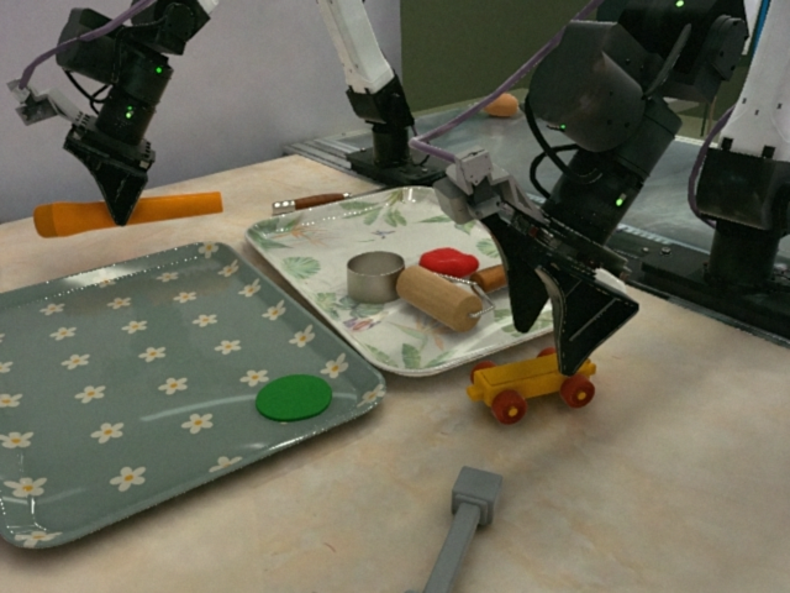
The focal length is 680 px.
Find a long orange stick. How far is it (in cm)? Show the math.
Position in the image: (84, 218)
Edges: (72, 202), (78, 234)
Apparent size = √((78 − 72)² + (234 − 202)²) = 33 px
Real size ≈ 4.1 cm
Depth = focal length × real size / apparent size = 680 × 4.1 / 33 = 84.5 cm
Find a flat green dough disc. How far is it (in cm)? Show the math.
Position in the image: (280, 407)
Edges: (255, 398), (332, 398)
Apparent size = 332 − 255 = 77 px
Real size ≈ 6.8 cm
Depth = focal length × real size / apparent size = 680 × 6.8 / 77 = 60.1 cm
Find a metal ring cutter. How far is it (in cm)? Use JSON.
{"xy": [370, 288], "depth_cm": 74.8}
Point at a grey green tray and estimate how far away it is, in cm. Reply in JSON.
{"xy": [152, 352], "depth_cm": 68.6}
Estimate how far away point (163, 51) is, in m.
0.830
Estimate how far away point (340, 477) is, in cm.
52.1
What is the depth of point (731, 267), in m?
0.694
